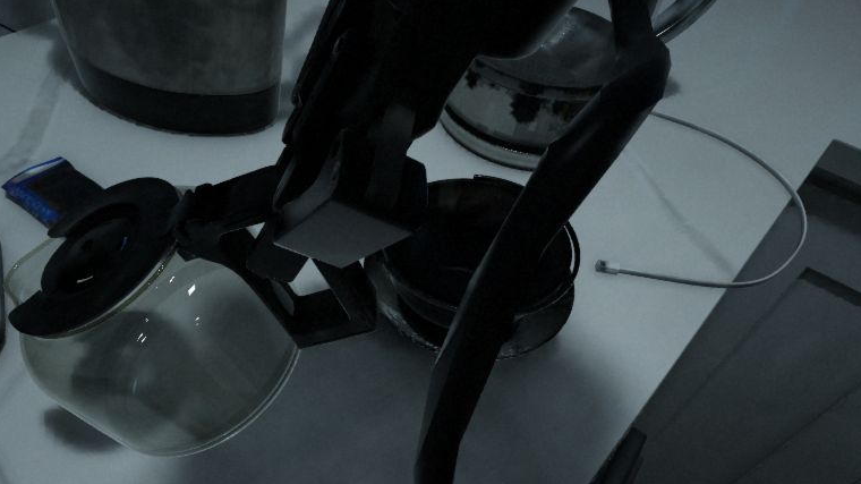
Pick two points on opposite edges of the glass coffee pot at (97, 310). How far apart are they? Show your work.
Real span ≈ 13.3 cm
Edges: (100, 191), (262, 412)
Span in pixels = √((262 − 100)² + (412 − 191)²) = 274 px
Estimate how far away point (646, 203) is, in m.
0.481
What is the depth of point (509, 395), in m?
0.363
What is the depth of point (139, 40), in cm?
43.8
